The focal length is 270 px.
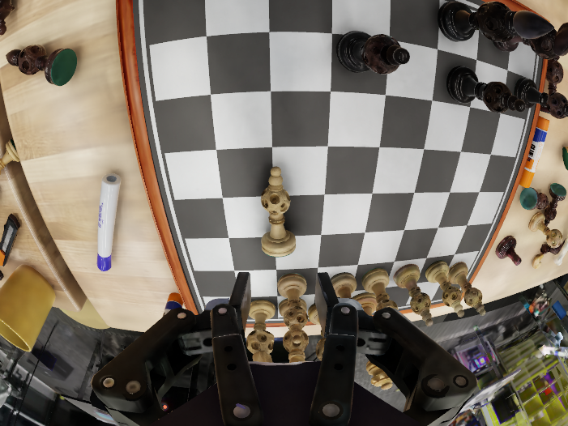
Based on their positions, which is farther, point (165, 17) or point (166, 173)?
point (166, 173)

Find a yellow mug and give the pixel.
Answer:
[10,309]

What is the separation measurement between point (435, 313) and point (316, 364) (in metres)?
0.365

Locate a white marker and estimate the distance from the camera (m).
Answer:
(106, 190), 0.195 m

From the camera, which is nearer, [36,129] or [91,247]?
[36,129]

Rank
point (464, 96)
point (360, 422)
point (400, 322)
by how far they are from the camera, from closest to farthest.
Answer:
point (360, 422), point (400, 322), point (464, 96)

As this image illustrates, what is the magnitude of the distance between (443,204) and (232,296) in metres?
0.200

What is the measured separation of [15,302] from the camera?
215 millimetres

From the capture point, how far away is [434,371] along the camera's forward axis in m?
0.075

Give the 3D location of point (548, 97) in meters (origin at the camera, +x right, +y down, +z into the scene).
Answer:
(0.209, -0.089, 0.127)

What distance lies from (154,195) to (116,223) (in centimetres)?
7.7

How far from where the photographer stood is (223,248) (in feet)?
0.762

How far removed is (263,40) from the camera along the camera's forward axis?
14.4cm

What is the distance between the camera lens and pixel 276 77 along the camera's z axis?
0.158 meters

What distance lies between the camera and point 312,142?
0.184 metres

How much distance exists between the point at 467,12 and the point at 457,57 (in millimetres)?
38

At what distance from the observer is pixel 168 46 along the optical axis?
14.0 centimetres

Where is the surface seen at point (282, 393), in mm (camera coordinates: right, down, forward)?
(0, 59, 75)

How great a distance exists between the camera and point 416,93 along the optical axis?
165 millimetres
